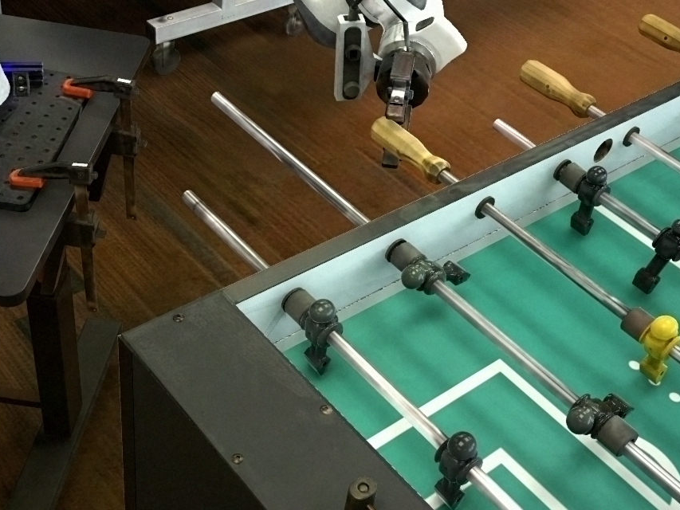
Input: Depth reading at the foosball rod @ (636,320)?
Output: About 106.7 cm
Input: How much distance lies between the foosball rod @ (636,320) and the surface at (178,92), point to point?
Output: About 195.7 cm
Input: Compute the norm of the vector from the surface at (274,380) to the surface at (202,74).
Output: About 208.7 cm
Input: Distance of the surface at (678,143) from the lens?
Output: About 149.6 cm
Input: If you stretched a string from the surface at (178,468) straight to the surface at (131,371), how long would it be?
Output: About 10.3 cm
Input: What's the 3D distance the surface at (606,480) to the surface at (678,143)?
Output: About 67.6 cm
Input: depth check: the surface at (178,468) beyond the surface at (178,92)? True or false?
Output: False
